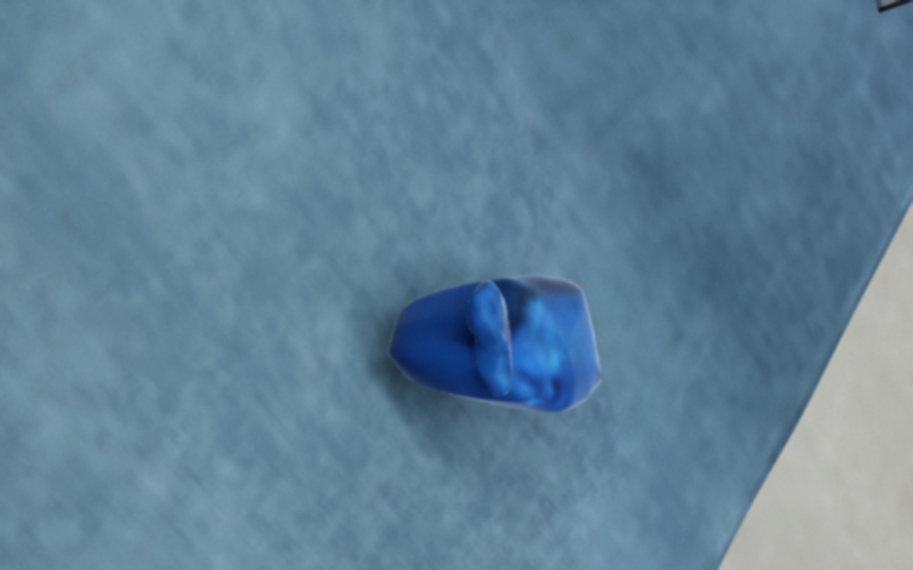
The span of the small blue container from edge to edge is 1.8 in.
The span of the small blue container along its longest direction is 3.0 in.
The small blue container has a depth from the camera of 25.7 in.
